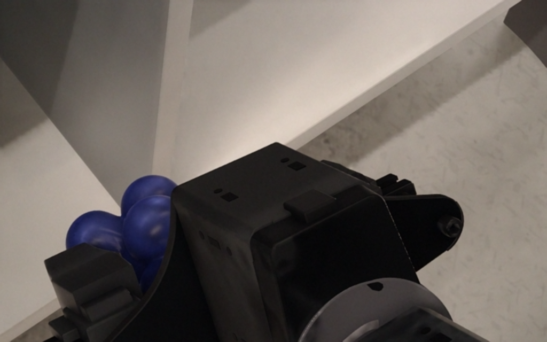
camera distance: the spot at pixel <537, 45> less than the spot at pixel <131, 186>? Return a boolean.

false

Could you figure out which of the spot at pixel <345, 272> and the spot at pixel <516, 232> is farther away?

spot at pixel <516, 232>

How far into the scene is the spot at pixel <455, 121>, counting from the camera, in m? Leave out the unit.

0.756

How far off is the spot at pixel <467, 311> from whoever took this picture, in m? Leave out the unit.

0.712

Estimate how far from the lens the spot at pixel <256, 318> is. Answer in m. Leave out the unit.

0.297

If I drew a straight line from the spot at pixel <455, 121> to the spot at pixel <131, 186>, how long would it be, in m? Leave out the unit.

0.391

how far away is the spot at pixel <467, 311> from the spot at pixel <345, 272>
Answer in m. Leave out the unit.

0.437

